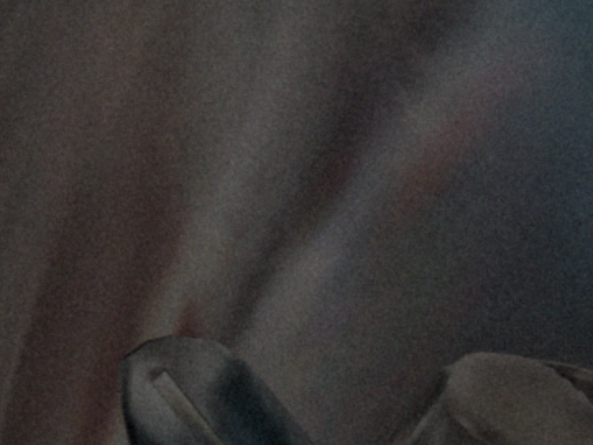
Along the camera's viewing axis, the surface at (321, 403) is 0.543 meters out.
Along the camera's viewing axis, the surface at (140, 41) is 0.465 meters out.
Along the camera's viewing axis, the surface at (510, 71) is 0.520 meters out.
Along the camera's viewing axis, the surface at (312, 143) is 0.506 meters out.
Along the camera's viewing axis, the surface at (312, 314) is 0.529 meters out.
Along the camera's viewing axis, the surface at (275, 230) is 0.511 meters out.
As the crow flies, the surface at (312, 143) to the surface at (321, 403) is 0.056 meters.
